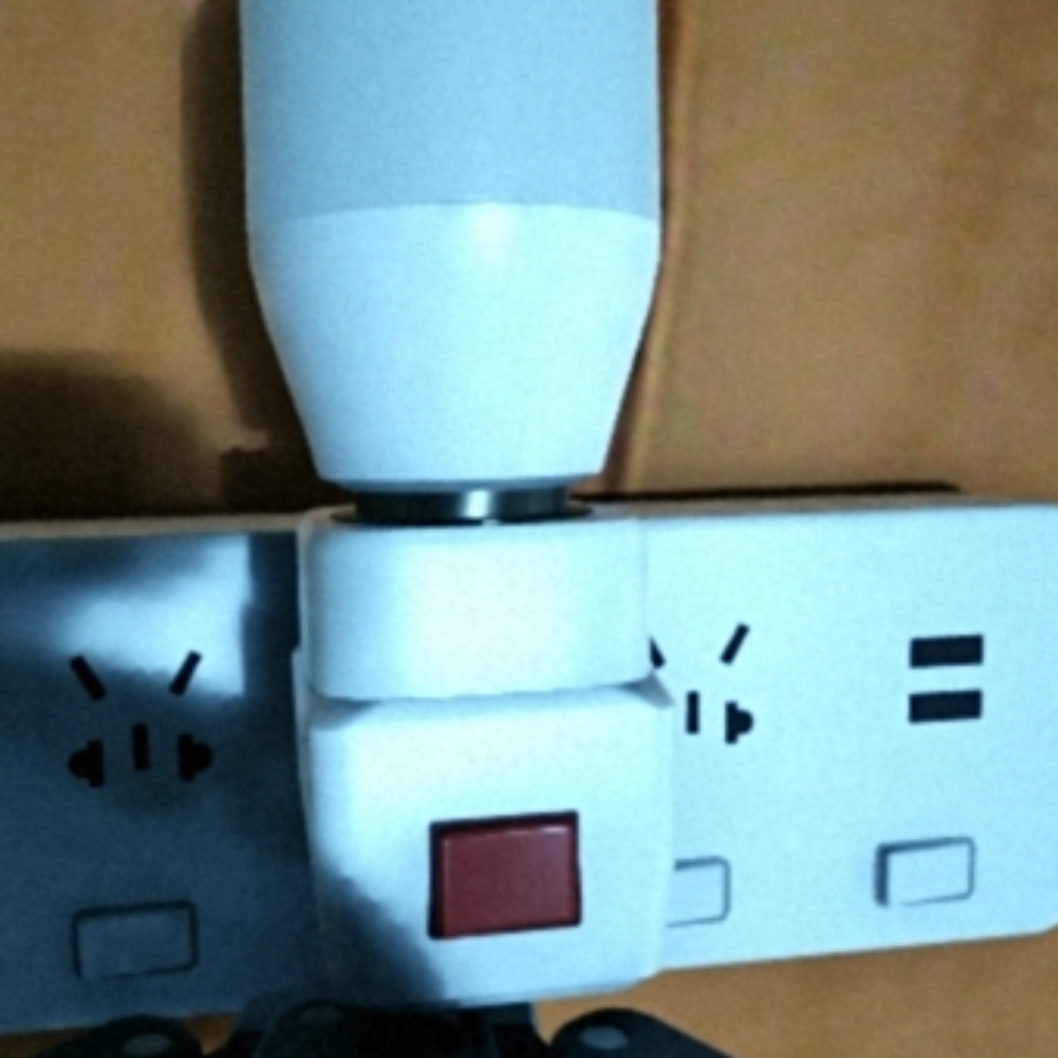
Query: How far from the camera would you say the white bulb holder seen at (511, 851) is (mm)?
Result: 129
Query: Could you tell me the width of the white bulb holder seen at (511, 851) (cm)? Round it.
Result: 4
